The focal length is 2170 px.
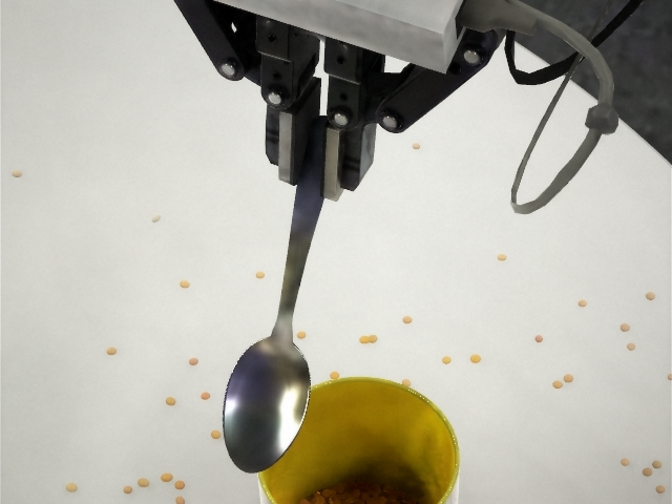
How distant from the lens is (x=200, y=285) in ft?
3.509

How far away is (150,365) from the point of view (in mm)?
1038

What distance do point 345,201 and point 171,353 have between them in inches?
5.02

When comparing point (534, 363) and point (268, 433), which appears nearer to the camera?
point (268, 433)

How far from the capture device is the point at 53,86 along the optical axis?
3.816 ft

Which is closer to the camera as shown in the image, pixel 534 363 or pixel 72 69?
pixel 534 363

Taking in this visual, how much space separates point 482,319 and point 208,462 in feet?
0.502

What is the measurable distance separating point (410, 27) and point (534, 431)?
0.447 metres

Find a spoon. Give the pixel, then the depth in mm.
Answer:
(261, 427), 823 mm

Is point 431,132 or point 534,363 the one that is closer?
point 534,363

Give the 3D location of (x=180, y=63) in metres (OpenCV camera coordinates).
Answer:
(-0.084, -0.102, 1.171)

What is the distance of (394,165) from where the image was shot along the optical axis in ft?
3.666

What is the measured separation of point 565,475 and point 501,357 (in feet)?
0.240

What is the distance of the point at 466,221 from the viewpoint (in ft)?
3.580

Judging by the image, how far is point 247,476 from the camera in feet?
3.263

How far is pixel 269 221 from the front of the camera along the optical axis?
3.594ft

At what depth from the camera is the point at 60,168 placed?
1.124 m

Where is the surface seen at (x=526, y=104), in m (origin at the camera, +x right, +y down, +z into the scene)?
(0.100, -0.078, 1.143)
